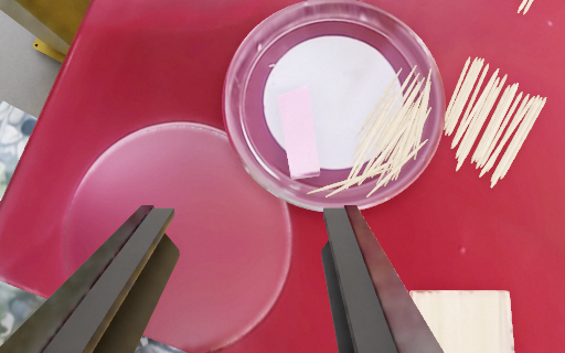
[request] Report fingertip-to-point (331,40) range. Answer in inches. No need to be exact.
[reply] 7 inches.
[request] What offset, measured in the gripper's frame, separates the fingertips from the clear round plastic dish near (318,40) (inches)? No need to be exact.
[reply] Right 1 inch, up 3 inches, forward 6 inches.
[request] Determine, in the wrist camera frame, whether the TCP must shift up or down to point straight at point (503,117).
[reply] Up.
